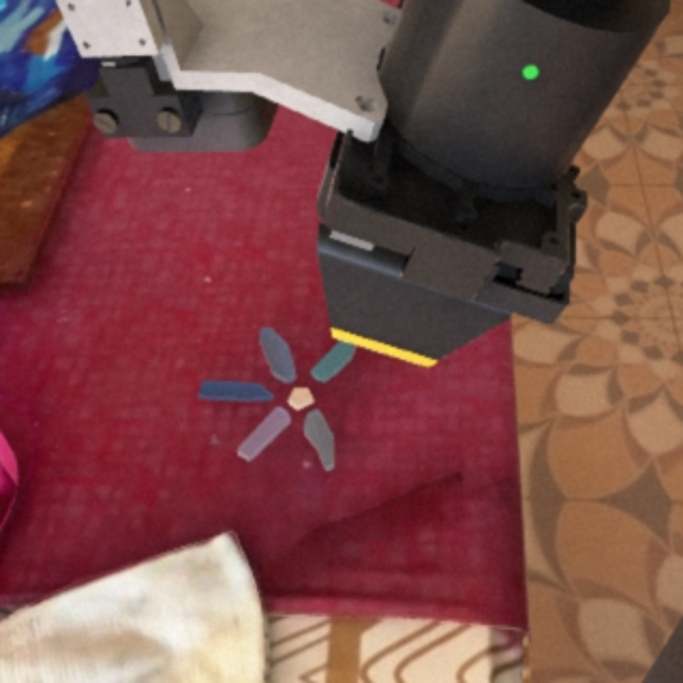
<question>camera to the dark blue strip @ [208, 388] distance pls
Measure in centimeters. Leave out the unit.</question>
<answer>35.0</answer>
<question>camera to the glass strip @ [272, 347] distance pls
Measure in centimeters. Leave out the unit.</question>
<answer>36.1</answer>
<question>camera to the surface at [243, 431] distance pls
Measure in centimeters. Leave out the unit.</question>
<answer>33.9</answer>
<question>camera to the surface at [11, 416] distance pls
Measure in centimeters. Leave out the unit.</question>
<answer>35.3</answer>
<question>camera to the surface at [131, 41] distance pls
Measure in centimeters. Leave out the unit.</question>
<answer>19.1</answer>
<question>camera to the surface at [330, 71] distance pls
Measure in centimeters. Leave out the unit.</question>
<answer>20.6</answer>
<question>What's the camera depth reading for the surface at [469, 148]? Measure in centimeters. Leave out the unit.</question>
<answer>19.8</answer>
